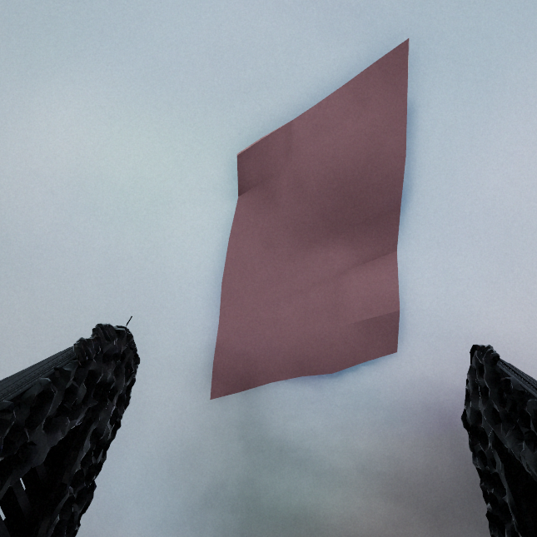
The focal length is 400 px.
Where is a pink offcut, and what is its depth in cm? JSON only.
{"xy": [340, 168], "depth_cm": 13.4}
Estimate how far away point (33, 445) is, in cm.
6.3
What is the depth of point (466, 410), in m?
0.091
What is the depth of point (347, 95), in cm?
13.6
